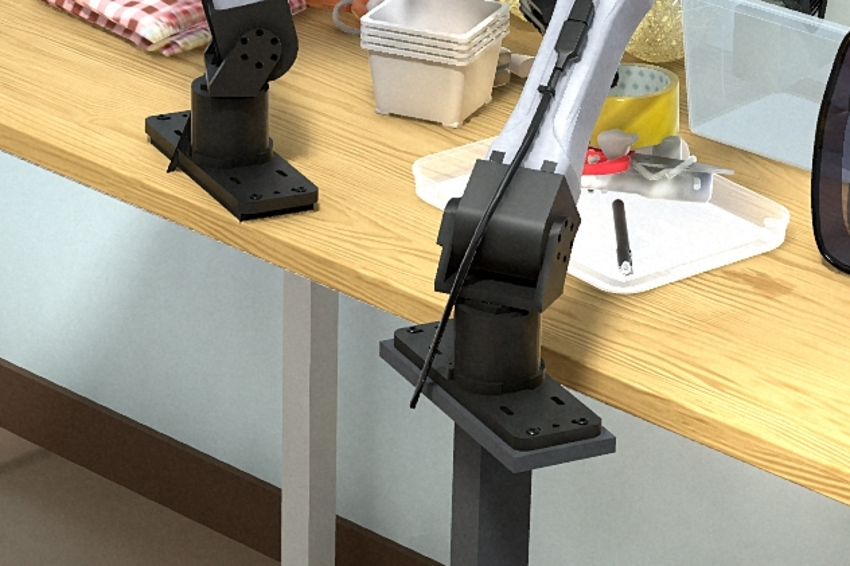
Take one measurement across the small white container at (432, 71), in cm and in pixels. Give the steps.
Physical size ≈ 11.1 cm
Edge pixels: (370, 64), (496, 64)
Size in the image = 496 − 370 = 126 px
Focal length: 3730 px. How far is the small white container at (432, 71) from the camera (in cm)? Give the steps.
Depth = focal length × physical size ÷ size in the image = 3730 × 11.1 ÷ 126 = 328.6 cm
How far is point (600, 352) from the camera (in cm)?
273.6
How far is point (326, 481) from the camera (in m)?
3.778
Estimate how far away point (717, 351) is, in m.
2.749
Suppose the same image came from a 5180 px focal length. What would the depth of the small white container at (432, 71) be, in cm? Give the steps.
Depth = focal length × physical size ÷ size in the image = 5180 × 11.1 ÷ 126 = 456.3 cm
